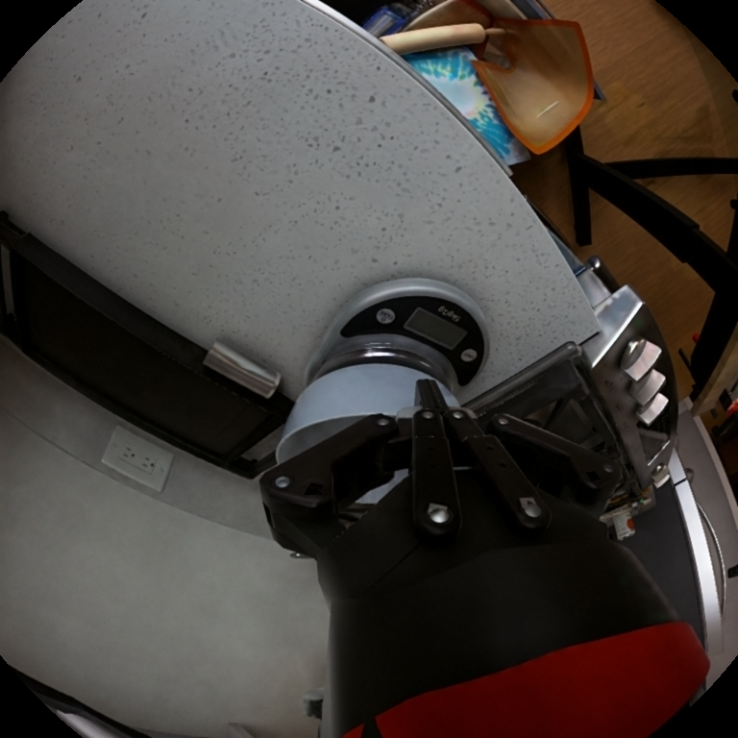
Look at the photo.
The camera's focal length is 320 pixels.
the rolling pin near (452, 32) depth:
16.4 inches
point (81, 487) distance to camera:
14.2 inches
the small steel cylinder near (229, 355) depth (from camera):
11.8 inches
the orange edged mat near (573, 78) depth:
16.2 inches
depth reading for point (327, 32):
4.7 inches
